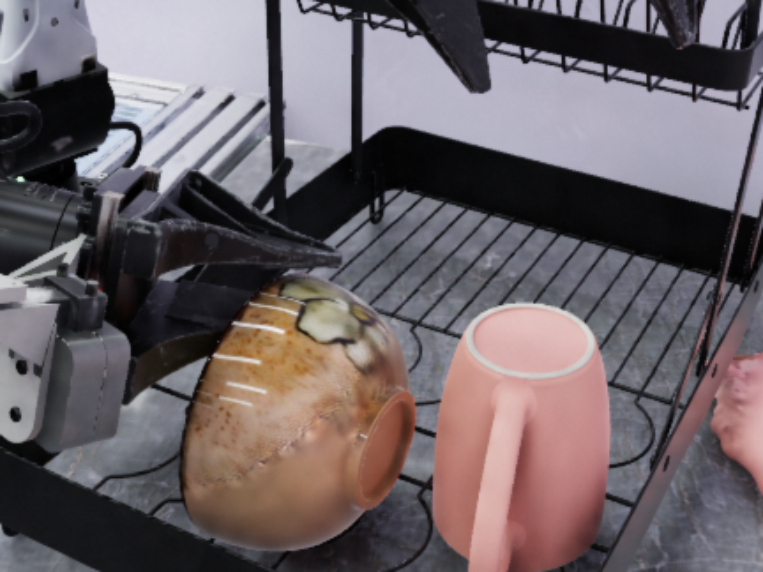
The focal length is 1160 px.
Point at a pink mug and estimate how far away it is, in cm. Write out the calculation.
Position in the image: (528, 403)
Opposite edges: (434, 449), (608, 449)
Span in pixels = 608 − 434 = 174 px
Actual span ≈ 7.8 cm
Depth = focal length × actual span / span in pixels = 1160 × 7.8 / 174 = 52.0 cm
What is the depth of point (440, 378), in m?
0.697
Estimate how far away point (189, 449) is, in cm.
48.6
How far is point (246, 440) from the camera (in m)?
0.479
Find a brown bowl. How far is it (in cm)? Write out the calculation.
Position in the image: (311, 424)
Opposite edges: (258, 550), (345, 289)
Span in pixels = √((345 − 258)² + (550 − 289)²) = 275 px
Actual span ≈ 12.1 cm
Depth = focal length × actual span / span in pixels = 1160 × 12.1 / 275 = 51.0 cm
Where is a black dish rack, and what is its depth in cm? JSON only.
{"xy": [25, 502], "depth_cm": 52.5}
